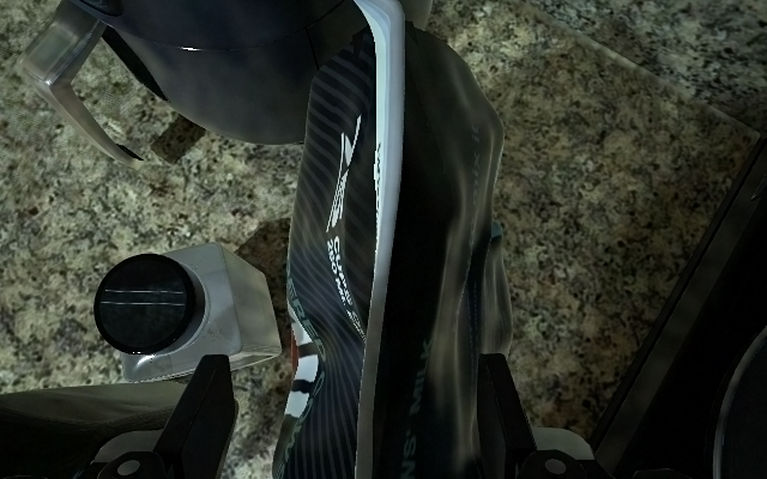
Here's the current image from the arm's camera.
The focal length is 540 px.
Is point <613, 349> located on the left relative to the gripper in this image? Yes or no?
No.
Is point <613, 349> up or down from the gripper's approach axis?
Move the gripper down.
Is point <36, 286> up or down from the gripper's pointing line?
It's down in the gripper's frame.
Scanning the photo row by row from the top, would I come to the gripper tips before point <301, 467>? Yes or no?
Yes.
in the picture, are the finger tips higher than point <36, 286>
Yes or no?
No.
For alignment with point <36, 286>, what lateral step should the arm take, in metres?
About 0.288 m left, I think.
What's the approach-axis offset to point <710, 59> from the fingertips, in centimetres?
33.9 cm along the approach axis.
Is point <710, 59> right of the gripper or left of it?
The answer is right.
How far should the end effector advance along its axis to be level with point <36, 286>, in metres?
Point <36, 286>: 0.283 m.
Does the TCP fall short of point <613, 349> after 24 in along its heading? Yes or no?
No.
